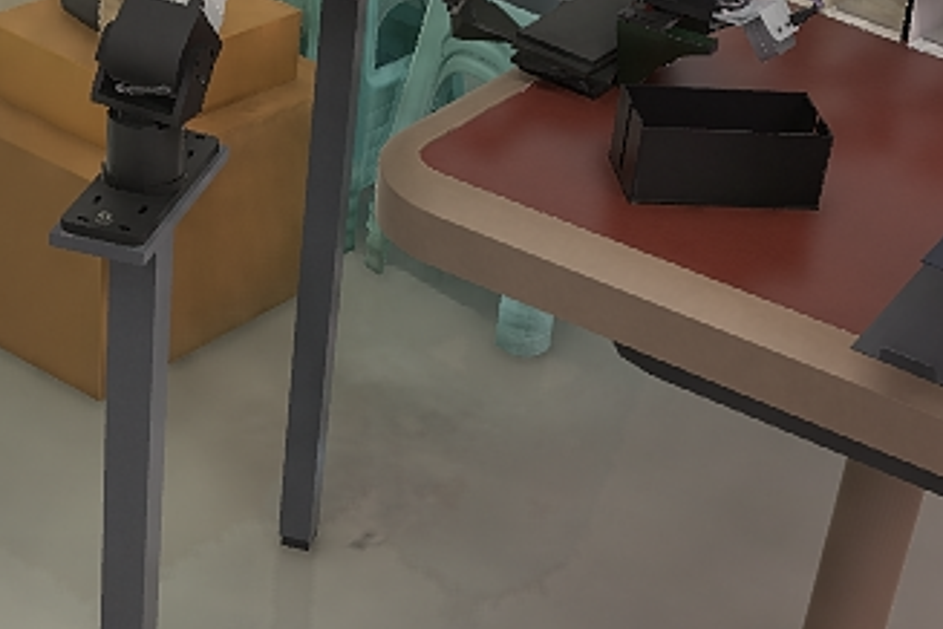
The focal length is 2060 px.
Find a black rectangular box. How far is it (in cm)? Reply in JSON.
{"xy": [725, 142], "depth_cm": 181.9}
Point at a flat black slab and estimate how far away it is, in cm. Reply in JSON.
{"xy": [595, 36], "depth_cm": 203.6}
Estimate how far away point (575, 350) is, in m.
3.149
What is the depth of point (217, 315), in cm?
303.3
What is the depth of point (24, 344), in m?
2.932
